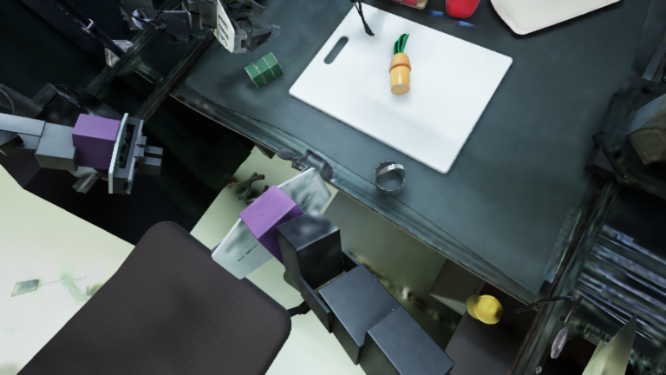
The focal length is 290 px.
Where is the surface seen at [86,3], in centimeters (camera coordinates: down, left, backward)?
(-39.7, 53.4, -62.7)

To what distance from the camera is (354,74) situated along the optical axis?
609mm

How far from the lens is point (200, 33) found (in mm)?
722

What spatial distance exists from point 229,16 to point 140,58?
395mm

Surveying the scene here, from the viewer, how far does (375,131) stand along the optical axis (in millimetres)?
562

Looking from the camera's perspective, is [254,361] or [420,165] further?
[254,361]

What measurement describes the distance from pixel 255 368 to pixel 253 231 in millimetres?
546

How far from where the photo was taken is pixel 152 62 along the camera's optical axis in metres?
0.717

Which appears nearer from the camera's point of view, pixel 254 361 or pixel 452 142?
pixel 452 142

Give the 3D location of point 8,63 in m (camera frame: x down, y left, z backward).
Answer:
(-0.257, 0.674, -0.602)

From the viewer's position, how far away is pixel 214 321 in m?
0.670

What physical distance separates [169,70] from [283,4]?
318 mm

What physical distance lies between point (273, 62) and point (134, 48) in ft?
1.316

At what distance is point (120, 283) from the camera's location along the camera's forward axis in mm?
734

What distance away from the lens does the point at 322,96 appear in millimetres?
604

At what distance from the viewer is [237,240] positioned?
0.871ft
